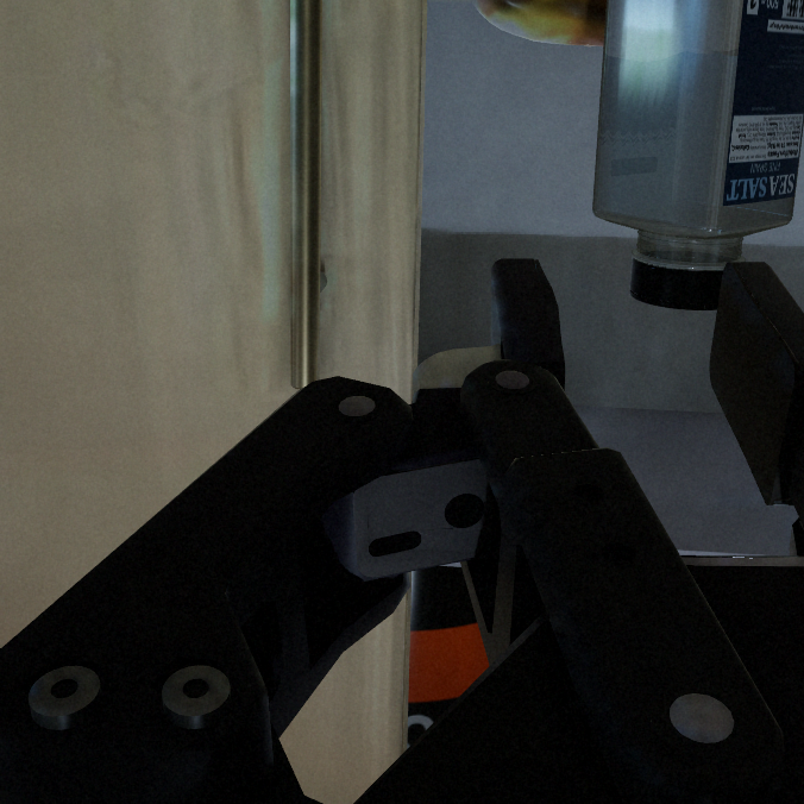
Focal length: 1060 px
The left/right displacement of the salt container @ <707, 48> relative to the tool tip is 3.4 inches to the right.
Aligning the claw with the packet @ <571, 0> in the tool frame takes 1.7 inches to the right and 1.1 inches down.
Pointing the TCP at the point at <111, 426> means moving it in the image down.
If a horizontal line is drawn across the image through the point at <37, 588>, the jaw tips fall above it.
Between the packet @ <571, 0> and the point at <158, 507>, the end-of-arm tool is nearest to the point at <158, 507>.
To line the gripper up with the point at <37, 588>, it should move 8.7 inches to the left and 10.3 inches down.
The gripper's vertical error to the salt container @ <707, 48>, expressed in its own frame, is 1.0 inches down.
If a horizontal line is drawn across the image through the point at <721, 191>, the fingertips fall below it.
